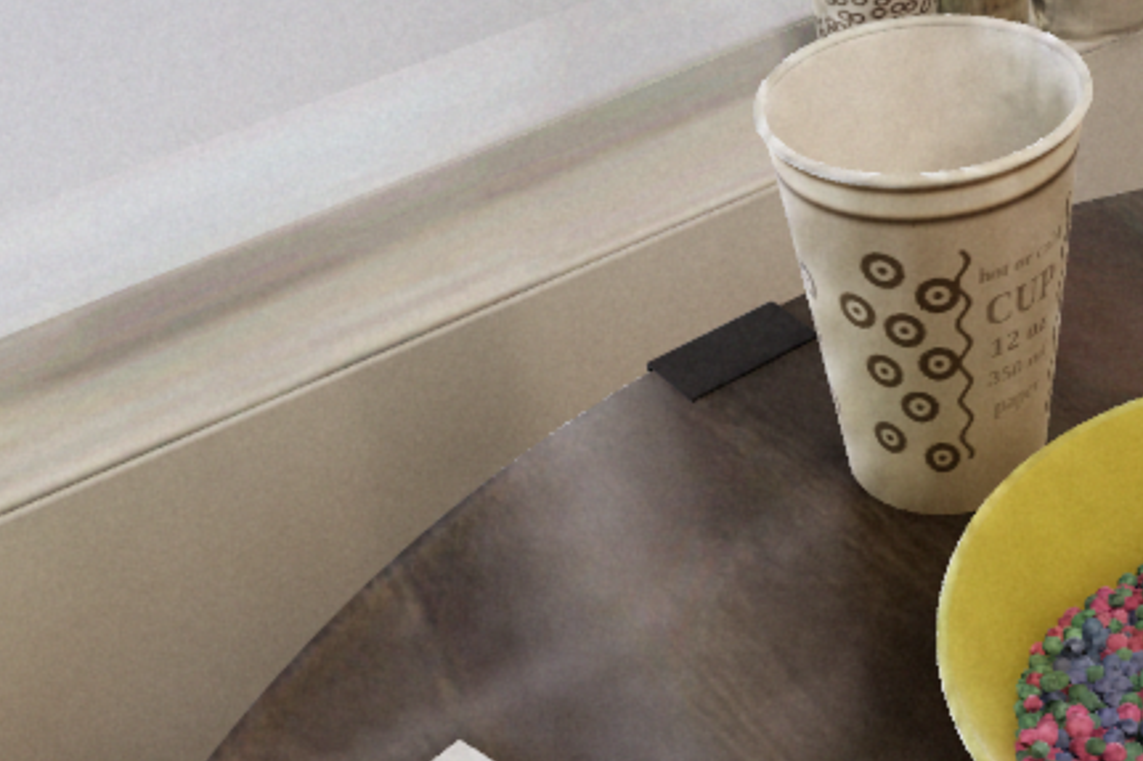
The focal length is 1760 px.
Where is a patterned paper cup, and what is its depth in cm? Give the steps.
Location: (945, 322)
Edge pixels: (870, 495), (934, 16)
Span in pixels = sqrt((934 - 870)^2 + (495 - 16)^2) = 483 px
Physical span ≈ 13.9 cm
Depth = focal length * physical span / span in pixels = 1760 * 13.9 / 483 = 50.7 cm
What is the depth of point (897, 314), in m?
0.47
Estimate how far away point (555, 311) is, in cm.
98.4
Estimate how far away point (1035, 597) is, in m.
0.43
